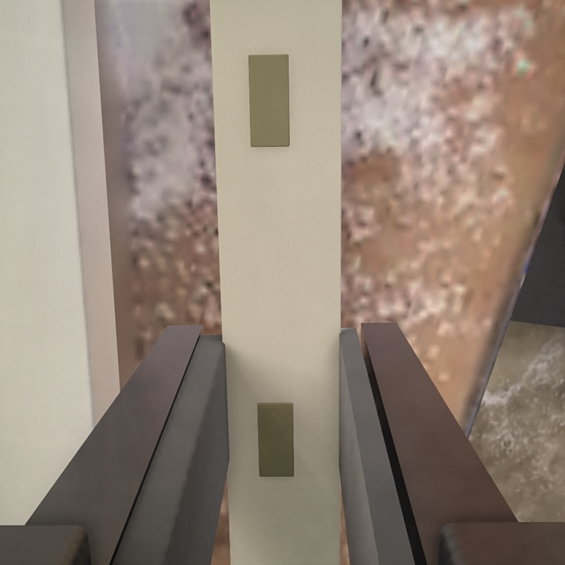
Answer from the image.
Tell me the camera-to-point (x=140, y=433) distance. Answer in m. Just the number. 0.053
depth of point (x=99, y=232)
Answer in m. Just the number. 0.107
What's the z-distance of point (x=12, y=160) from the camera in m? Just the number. 0.095
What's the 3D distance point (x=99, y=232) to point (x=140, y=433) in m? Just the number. 0.060
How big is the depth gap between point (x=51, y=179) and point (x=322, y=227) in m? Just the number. 0.025
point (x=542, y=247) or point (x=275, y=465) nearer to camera point (x=275, y=465)
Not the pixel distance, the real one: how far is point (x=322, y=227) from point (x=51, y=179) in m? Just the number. 0.046
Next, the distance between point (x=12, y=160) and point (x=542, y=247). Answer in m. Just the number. 0.928
